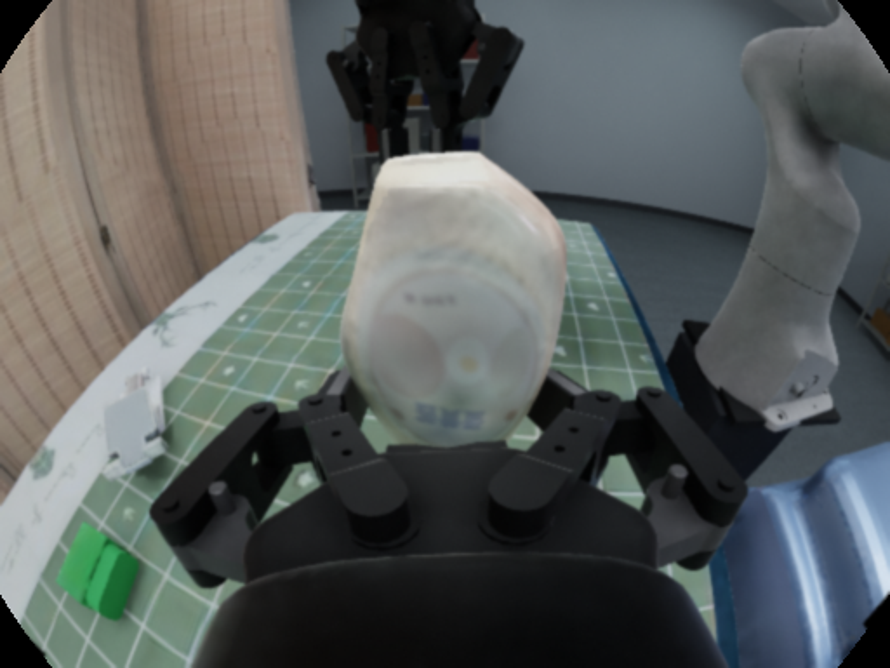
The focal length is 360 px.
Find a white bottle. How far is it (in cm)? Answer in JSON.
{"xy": [447, 286], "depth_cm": 9.2}
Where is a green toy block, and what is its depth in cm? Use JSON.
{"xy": [117, 566], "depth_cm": 13.3}
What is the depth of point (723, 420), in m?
0.274
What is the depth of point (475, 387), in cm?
11.0
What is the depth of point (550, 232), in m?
0.090
